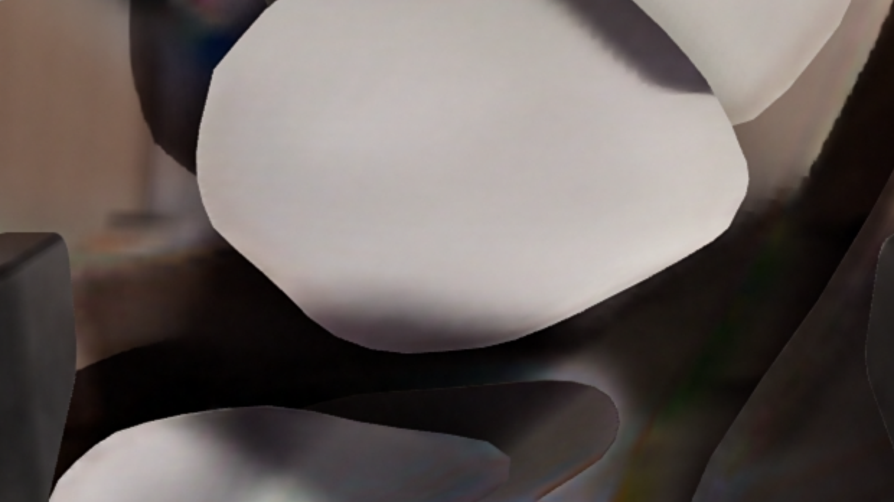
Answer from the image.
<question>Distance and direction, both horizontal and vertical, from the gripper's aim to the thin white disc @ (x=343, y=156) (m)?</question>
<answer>left: 0.01, up: 0.00</answer>
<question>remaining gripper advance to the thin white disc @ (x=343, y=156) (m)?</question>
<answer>0.02</answer>
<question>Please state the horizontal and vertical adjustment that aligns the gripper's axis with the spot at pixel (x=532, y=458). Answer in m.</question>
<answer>right: 0.01, down: 0.04</answer>
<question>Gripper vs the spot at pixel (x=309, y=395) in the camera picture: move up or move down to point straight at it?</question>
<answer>down</answer>
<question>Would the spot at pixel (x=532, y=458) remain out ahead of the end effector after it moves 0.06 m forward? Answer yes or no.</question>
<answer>No.</answer>
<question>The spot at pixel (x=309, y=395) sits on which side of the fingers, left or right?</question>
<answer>left</answer>
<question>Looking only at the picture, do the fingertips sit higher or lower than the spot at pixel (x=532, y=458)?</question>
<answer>Higher.</answer>
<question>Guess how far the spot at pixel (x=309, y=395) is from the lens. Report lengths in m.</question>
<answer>0.16</answer>
